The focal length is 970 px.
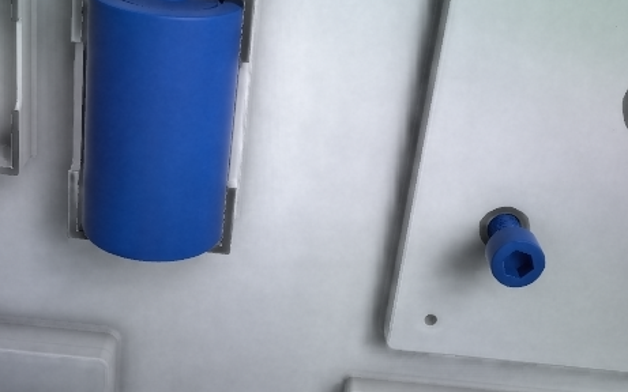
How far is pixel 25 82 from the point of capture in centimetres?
22.9

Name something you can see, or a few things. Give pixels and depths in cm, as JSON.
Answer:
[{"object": "large blue cylinder", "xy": [136, 86], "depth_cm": 20.2}, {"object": "blue bolt", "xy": [508, 241], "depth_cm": 22.5}]

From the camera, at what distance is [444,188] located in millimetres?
239

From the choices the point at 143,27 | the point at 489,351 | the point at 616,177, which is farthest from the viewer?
the point at 489,351

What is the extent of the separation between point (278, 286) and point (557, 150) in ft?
0.267

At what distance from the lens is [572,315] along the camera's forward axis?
0.255m

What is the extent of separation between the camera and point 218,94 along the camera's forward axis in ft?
0.687

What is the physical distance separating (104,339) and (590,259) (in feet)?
0.426

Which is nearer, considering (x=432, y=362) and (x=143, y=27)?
(x=143, y=27)

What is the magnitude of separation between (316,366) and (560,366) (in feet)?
0.225

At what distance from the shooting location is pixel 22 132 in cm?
23.2

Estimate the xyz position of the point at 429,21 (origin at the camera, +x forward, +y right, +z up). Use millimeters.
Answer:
(230, 27, 41)

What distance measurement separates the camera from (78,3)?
8.15 inches

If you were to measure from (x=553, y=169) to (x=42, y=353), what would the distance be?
139 millimetres

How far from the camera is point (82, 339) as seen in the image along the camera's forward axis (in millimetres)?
261

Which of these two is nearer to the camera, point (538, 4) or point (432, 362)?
point (538, 4)

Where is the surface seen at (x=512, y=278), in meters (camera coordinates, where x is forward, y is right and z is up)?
(0.228, 0.047, -0.019)

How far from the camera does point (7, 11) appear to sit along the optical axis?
0.745ft
